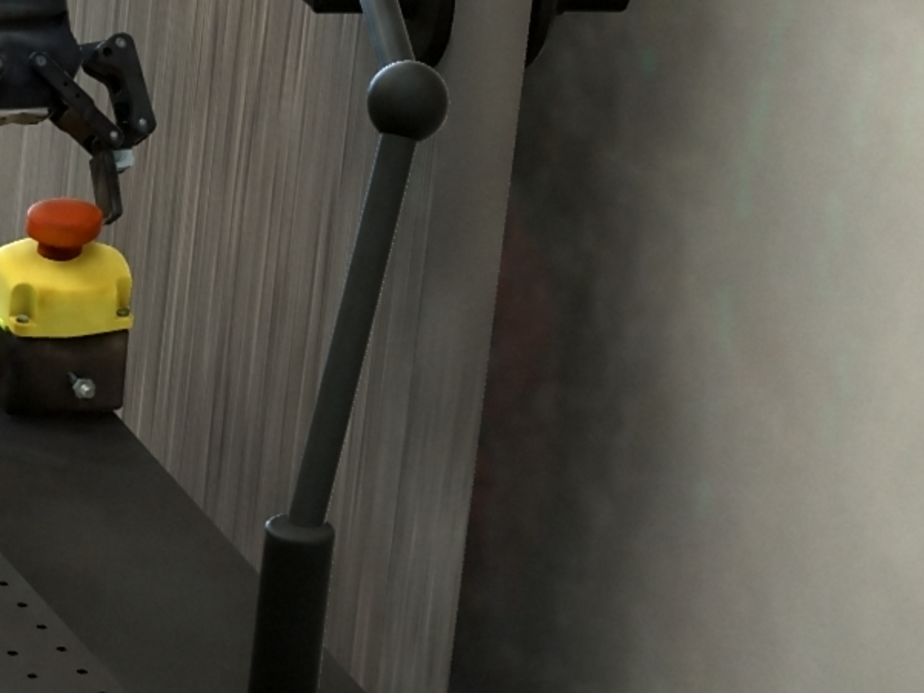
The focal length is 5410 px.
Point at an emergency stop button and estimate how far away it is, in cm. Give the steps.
Pixel: (60, 361)
Edge pixels: (48, 199), (48, 413)
Span in the image = 413 - 199 = 214 px
Actual span ~ 11.4 cm
Depth = focal length * actual span / span in the image = 5410 * 11.4 / 214 = 288.2 cm
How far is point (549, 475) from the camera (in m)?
3.29
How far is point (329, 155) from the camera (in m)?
3.13
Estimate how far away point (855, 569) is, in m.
2.96
